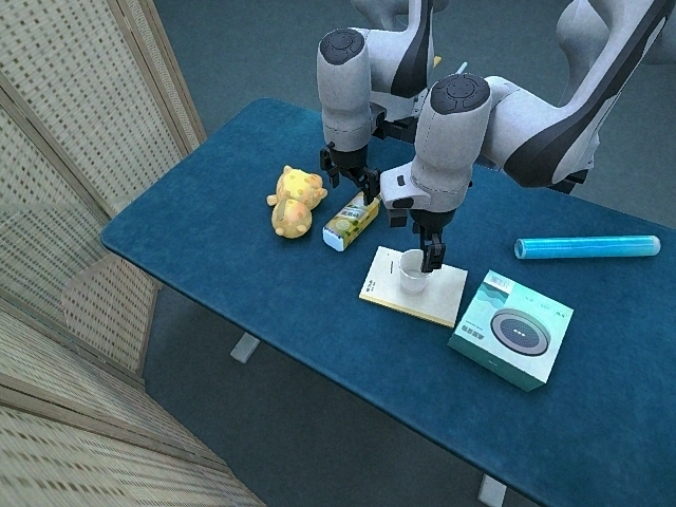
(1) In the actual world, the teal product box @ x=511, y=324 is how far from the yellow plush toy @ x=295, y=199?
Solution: roughly 54.0cm
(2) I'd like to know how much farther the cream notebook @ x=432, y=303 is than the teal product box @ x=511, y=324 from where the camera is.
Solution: roughly 11.1cm
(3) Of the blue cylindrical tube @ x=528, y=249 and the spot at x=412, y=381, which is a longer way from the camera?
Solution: the blue cylindrical tube @ x=528, y=249
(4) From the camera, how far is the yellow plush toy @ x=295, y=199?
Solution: roughly 90.8cm
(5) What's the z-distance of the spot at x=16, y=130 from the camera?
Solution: roughly 99.4cm
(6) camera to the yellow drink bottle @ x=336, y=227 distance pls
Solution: roughly 86.8cm
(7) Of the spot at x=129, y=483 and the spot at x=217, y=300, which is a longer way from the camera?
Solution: the spot at x=217, y=300
